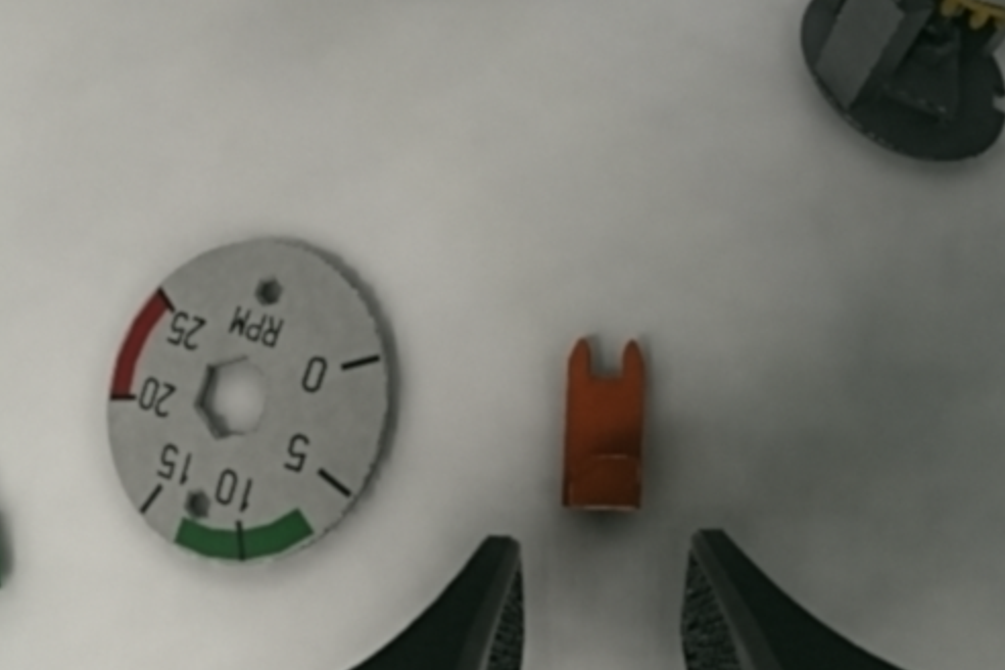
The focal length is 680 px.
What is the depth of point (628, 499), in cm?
11.7
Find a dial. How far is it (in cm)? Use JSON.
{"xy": [336, 342], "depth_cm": 14.1}
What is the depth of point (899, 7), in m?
0.120
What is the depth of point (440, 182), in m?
0.156
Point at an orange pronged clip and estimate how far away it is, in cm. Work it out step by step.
Position in the image: (607, 421)
Edge pixels: (566, 422), (643, 425)
Size in the image = sqrt((643 - 566)^2 + (425 - 422)^2) = 77 px
Real size: about 1.6 cm
Distance from the camera = focal length * real size / size in the image = 680 * 1.6 / 77 = 14.1 cm
